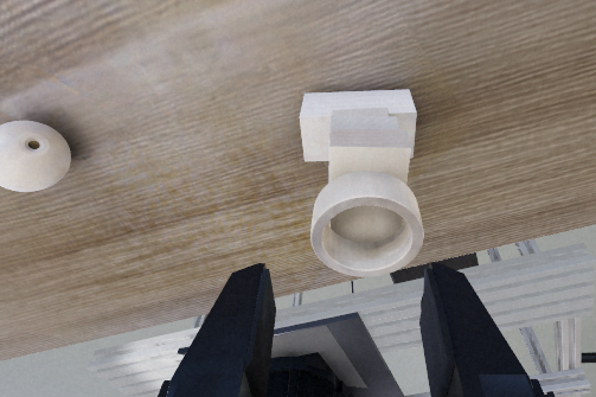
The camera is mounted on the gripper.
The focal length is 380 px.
Tell me if the tool tip is pointed at the light wooden ring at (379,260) with no more than 3 centimetres of miss.
(a) Yes (b) No
(a)
Would the light wooden ball remain out ahead of the end effector after it moves 21 centimetres forward?
(a) No (b) Yes
(a)
Tell me which way, left or right, the TCP should go for pixel (82,311).
(a) left (b) right
(a)
How far forward of the tool tip is the flat wooden block at (380,158), along the tool axis?
(a) 3.4 centimetres (b) 1.5 centimetres (c) 0.7 centimetres
(a)
Looking at the image, does the flat wooden block at (380,158) sit to the right of the end effector?
(a) Yes (b) No
(a)
How big is the sideways gap from the hand to the light wooden ball, and which way?
(a) right by 18.0 centimetres (b) left by 18.0 centimetres
(b)
How far should I advance the hand so its fingertips are level with the light wooden ring?
(a) 0.5 centimetres (b) 2.3 centimetres (c) 1.1 centimetres
(b)
